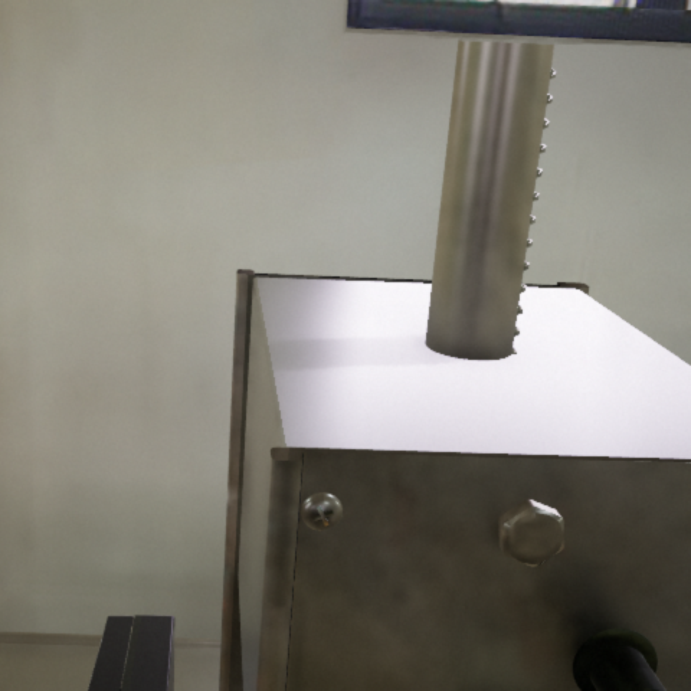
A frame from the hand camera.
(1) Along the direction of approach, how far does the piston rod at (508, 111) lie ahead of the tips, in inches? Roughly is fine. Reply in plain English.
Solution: Projected onto the approach axis, the distance from the fingertips to the piston rod at (508, 111) comes to 4 inches.
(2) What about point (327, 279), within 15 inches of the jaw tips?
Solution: Yes
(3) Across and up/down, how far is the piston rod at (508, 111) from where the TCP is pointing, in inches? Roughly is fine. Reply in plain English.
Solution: Lining up the fingers on the piston rod at (508, 111) means moving them 3 inches to the right and 4 inches up.
